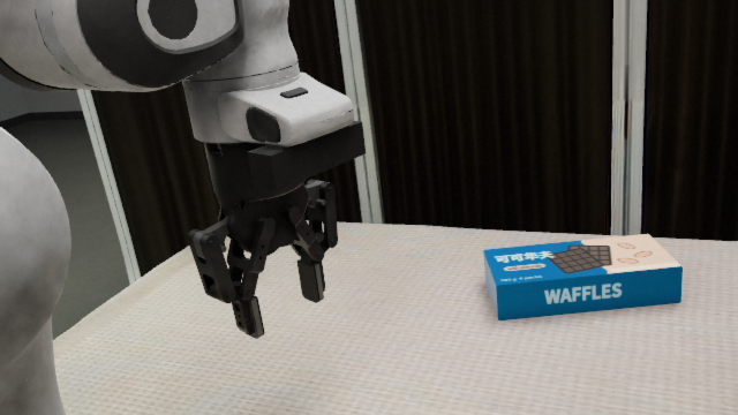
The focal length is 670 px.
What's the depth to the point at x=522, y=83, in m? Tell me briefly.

Seen from the camera, the point at x=522, y=83 lies at a depth of 1.3 m.

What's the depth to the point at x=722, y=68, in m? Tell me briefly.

Seen from the camera, the point at x=722, y=68 lies at a depth of 1.2 m.

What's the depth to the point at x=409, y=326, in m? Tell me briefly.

Seen from the camera, the point at x=409, y=326 lies at a depth of 0.8 m.

